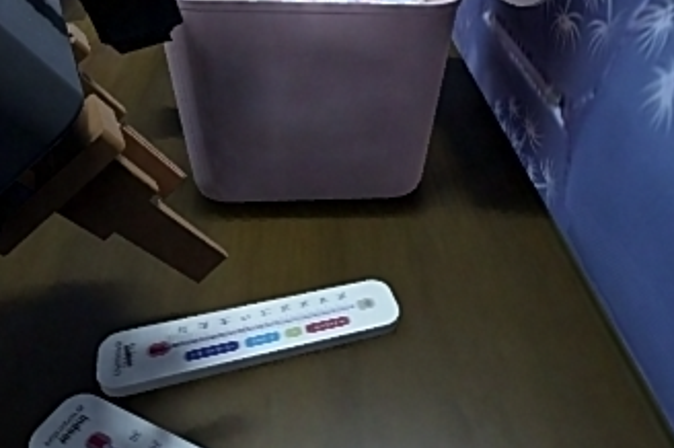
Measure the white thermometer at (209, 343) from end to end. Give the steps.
Physical span ≈ 14.3 cm
Edge pixels: (97, 370), (394, 299)
Span in pixels = √((394 − 97)² + (370 − 299)²) = 305 px
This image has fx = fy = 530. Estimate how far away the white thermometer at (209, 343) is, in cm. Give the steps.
Depth = focal length × physical span / span in pixels = 530 × 14.3 / 305 = 24.8 cm
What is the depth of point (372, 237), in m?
0.326
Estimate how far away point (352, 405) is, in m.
0.240
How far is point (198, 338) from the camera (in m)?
0.252
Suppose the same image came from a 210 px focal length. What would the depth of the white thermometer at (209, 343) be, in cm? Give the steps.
Depth = focal length × physical span / span in pixels = 210 × 14.3 / 305 = 9.8 cm
